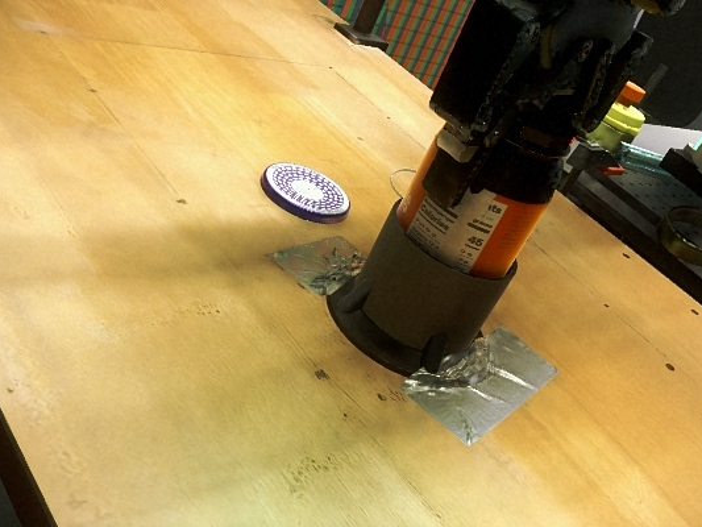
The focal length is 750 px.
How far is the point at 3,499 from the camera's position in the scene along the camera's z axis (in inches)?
47.41

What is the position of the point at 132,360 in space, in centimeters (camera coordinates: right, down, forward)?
(-9.8, 4.4, 34.0)

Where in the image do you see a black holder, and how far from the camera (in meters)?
(406, 303), 0.405 meters

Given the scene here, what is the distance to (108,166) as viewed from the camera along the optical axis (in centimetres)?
46.3

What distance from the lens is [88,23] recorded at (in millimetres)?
630

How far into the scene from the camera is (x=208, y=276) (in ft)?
1.357

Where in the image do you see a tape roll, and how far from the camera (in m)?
(690,214), 0.846 m

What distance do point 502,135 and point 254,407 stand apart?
0.567 ft

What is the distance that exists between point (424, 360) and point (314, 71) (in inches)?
17.15

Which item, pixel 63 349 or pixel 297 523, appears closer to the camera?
pixel 297 523

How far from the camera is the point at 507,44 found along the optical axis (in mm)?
307

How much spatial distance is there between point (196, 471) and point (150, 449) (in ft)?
0.067

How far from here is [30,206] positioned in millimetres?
401

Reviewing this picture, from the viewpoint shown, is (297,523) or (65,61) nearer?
(297,523)

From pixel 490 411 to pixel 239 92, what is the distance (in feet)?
1.191

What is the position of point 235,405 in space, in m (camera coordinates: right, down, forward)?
(-0.053, 0.065, 0.343)

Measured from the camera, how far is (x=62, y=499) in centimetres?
27.2

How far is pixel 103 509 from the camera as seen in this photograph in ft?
0.902
